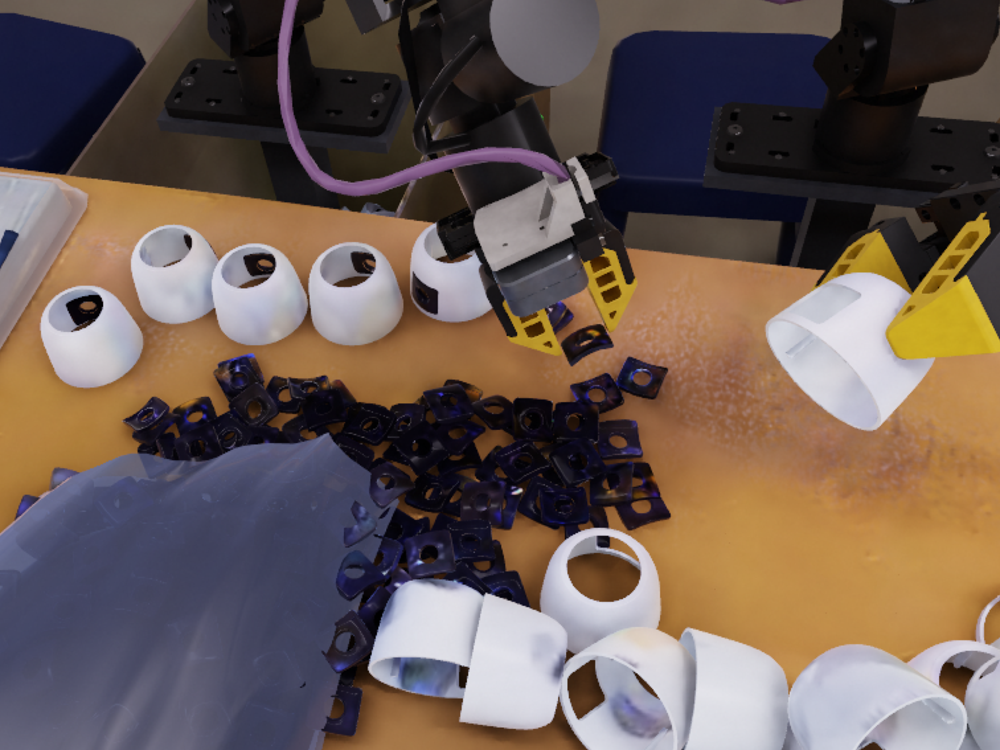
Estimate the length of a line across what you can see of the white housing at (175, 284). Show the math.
Actual span ≈ 7.4 cm
Opposite edges: (175, 225), (175, 323)
Apparent span = 323 - 225 = 98 px
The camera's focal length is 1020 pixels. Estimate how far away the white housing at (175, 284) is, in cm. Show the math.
Depth = focal length × actual span / apparent span = 1020 × 7.4 / 98 = 77.0 cm
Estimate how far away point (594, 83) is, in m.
1.96
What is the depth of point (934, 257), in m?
0.51
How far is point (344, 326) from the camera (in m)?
0.71
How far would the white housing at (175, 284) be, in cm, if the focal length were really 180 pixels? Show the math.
Depth = focal length × actual span / apparent span = 180 × 7.4 / 98 = 13.6 cm
